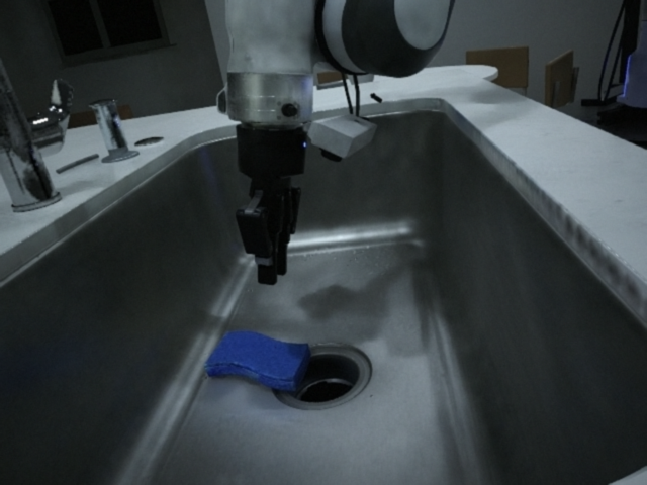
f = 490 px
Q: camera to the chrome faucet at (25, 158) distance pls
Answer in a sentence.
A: The distance from the camera to the chrome faucet at (25, 158) comes out to 48.4 centimeters.
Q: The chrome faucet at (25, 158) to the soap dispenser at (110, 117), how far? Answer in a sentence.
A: The segment joining the chrome faucet at (25, 158) and the soap dispenser at (110, 117) has a length of 20.6 centimeters.
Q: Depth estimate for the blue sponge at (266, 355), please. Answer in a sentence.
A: Along the camera's viewing axis, the blue sponge at (266, 355) is 57.8 centimeters out.
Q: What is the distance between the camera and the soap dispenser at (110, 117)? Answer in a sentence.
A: The photo places the soap dispenser at (110, 117) at a depth of 67.0 centimeters.
